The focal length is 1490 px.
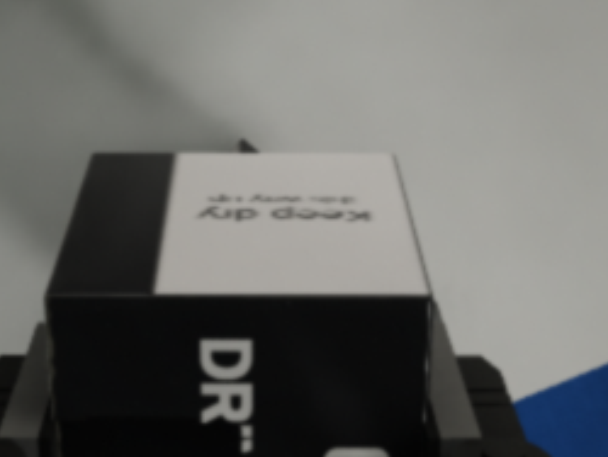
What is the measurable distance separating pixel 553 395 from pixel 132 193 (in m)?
0.362

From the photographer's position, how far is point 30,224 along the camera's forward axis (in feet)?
1.035

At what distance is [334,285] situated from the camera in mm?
182

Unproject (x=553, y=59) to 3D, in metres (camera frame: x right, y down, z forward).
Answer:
(0.051, -0.035, 0.306)

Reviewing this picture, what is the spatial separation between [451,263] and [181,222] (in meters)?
0.132

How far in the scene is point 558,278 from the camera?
325 mm

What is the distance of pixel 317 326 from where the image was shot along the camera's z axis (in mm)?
181

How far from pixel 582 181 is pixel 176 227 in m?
0.141

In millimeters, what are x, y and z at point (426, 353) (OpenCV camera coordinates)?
(15, 15, 183)

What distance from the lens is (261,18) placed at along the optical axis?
30.0 centimetres

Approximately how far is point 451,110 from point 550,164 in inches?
0.97

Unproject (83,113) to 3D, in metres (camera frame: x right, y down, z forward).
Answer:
(-0.046, -0.024, 0.306)

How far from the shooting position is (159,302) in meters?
0.179

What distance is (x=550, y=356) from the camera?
1.091 ft

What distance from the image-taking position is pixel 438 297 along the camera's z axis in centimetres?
32.6

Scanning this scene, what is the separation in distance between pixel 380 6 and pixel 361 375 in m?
0.133

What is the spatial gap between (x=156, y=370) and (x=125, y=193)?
3.7 cm

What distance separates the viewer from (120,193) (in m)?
0.211
